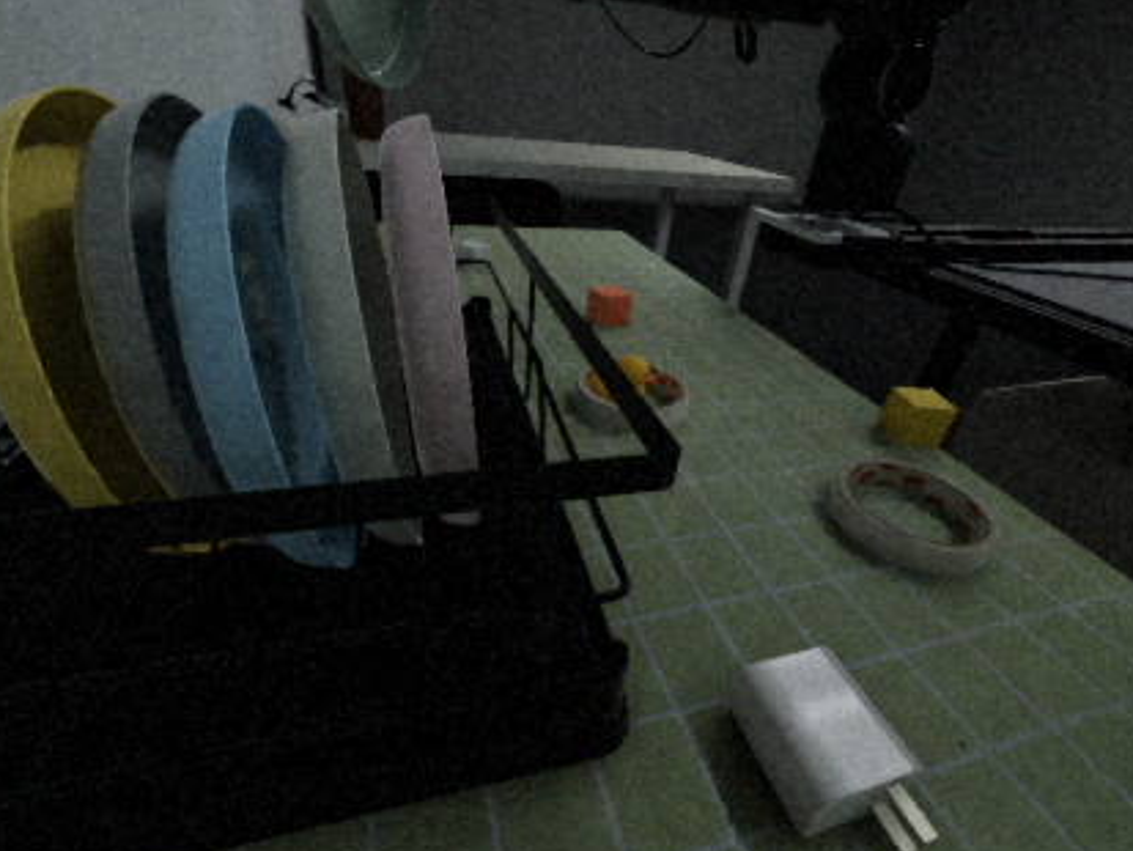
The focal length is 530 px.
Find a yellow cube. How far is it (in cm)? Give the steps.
Location: (909, 415)
Edge pixels: (902, 444), (929, 389)
Size in pixels = sqrt((929 - 902)^2 + (444 - 389)^2) = 61 px
Actual size: about 5.0 cm
Depth = focal length * actual size / size in pixels = 530 * 5.0 / 61 = 43.4 cm
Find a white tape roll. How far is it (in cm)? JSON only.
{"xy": [947, 495], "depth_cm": 34.6}
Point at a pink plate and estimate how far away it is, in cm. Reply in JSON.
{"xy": [434, 308], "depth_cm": 17.0}
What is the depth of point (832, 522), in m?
0.33
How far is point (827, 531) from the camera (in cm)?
32.4
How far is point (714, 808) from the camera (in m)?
0.19
